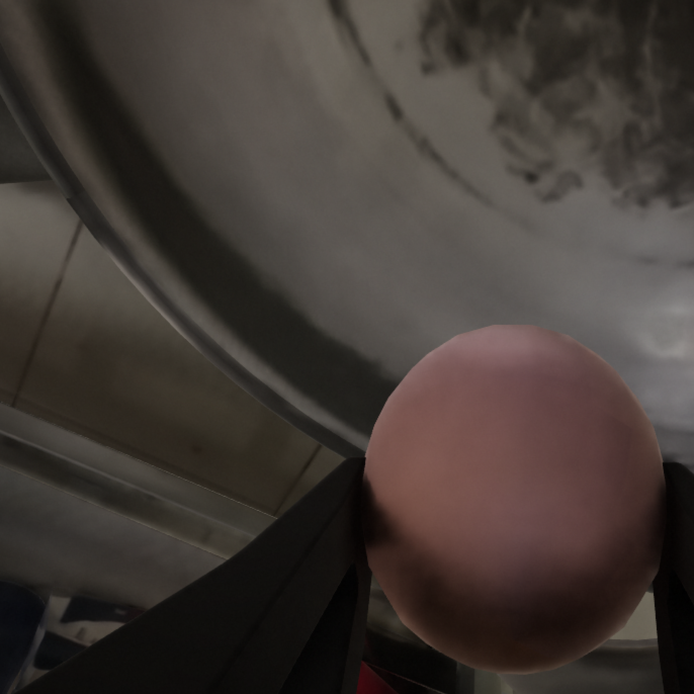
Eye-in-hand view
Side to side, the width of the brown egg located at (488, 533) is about 4cm.
